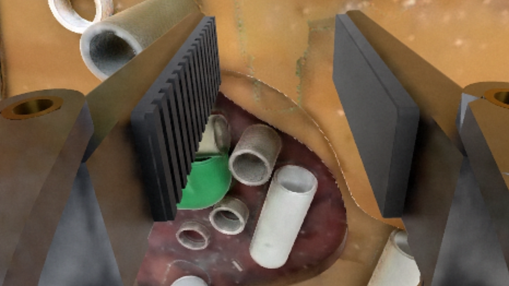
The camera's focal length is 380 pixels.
- length of the grey-brown pipe stub seen at (251,161) (cm): 3.5
- the grey pipe ring seen at (236,206) z distance from camera (cm): 25.0
- the grey-brown pipe stub seen at (251,161) measured width (cm): 2.3
- object width the white pipe seen at (285,213) (cm): 2.6
- the grey pipe ring seen at (236,206) width, estimated (cm): 2.4
- the grey-brown pipe stub seen at (251,161) distance to camera (cm): 22.7
